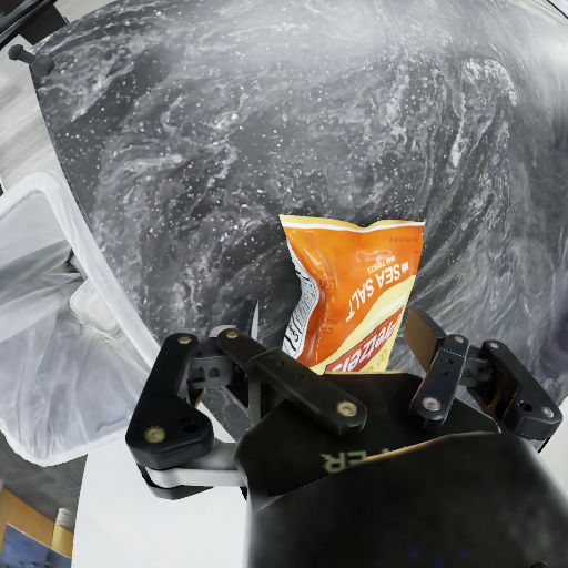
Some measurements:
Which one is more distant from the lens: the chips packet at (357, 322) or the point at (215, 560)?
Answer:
the point at (215, 560)
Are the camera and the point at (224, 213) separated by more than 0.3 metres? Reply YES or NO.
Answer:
NO
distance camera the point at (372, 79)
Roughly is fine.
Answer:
0.15 metres
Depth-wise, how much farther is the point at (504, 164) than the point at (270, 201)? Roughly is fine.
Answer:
0.05 metres
